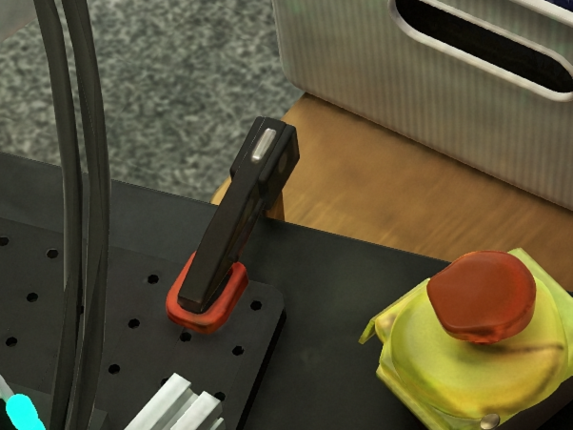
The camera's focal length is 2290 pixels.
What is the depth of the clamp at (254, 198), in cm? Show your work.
Real span ≈ 10.8 cm
Edge pixels: (190, 328), (291, 124)
Span in pixels = sqrt((291 - 190)^2 + (328 - 124)^2) = 228 px
Distance = focal length * real span / span in pixels = 2290 * 10.8 / 228 = 108.5 cm
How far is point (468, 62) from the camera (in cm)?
114.4
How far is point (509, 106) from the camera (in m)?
1.16
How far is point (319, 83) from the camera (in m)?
1.24
